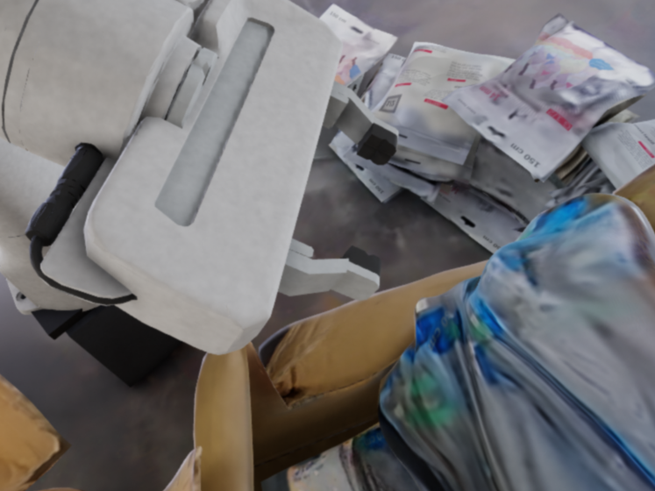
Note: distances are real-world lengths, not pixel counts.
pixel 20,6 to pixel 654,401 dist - 47 cm
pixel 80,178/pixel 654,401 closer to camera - Pixel 80,178
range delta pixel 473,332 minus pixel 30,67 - 28 cm
